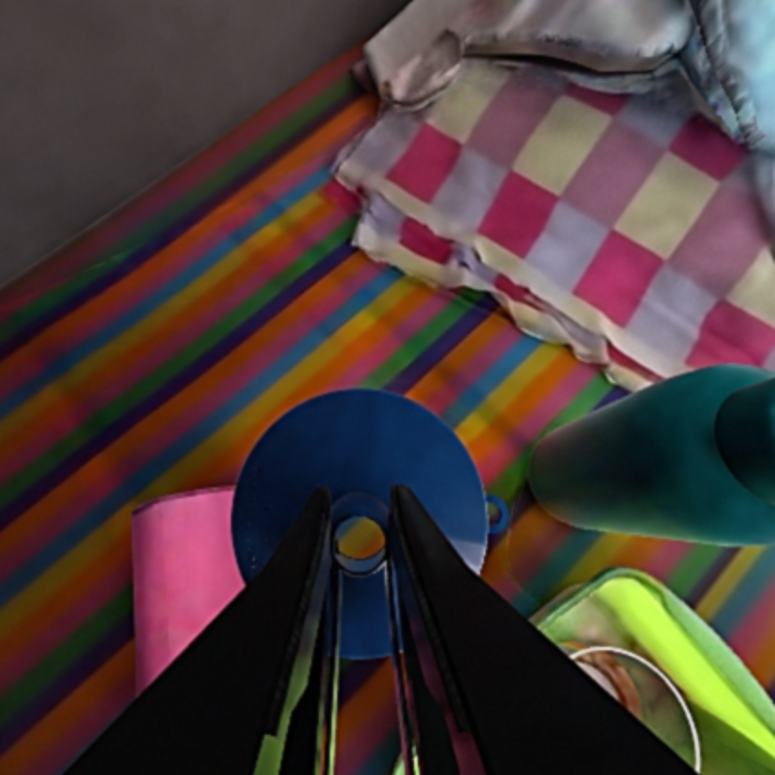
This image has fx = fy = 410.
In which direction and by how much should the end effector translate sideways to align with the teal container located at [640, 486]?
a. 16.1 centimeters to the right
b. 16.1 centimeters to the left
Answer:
a
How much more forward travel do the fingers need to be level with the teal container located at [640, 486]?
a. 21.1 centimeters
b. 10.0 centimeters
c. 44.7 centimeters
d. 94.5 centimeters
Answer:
b
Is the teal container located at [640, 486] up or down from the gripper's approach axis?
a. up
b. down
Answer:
b
